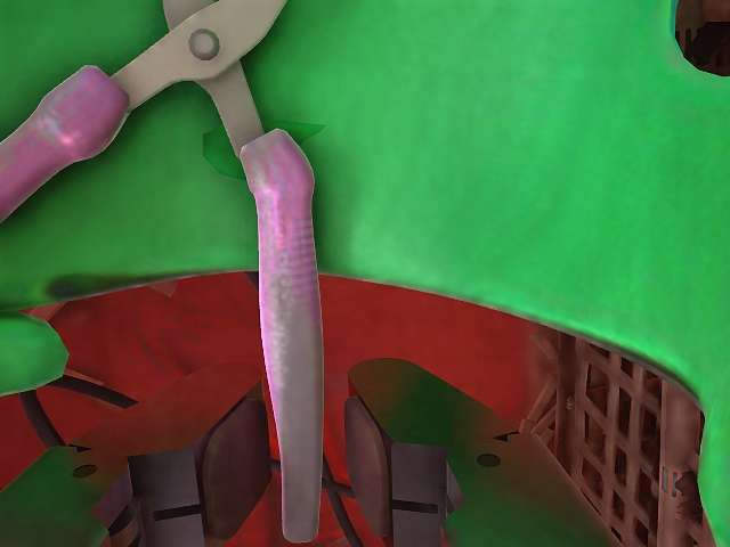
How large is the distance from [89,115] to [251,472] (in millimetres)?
97

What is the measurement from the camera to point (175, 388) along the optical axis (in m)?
0.177

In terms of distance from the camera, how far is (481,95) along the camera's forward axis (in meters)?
0.159

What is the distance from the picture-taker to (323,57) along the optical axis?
0.166 m

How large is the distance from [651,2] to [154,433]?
0.487ft

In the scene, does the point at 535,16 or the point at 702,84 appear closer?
the point at 702,84

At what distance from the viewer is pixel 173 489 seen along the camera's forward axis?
15.0 centimetres

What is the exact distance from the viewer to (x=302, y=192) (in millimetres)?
153

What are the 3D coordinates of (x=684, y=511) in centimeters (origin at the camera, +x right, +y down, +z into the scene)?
(16.8, 12.5, 34.3)

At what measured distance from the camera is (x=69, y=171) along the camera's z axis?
158 mm

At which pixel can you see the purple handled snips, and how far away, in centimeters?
(29, 157), 14.0 centimeters

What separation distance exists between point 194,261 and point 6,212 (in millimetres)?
44

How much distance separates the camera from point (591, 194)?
0.139 meters

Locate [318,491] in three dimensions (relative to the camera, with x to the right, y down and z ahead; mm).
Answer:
(-12, 55, 165)

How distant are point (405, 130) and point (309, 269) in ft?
0.142

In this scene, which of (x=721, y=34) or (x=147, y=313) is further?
(x=147, y=313)

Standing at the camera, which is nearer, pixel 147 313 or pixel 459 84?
pixel 459 84

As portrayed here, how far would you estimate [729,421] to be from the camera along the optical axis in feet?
0.319
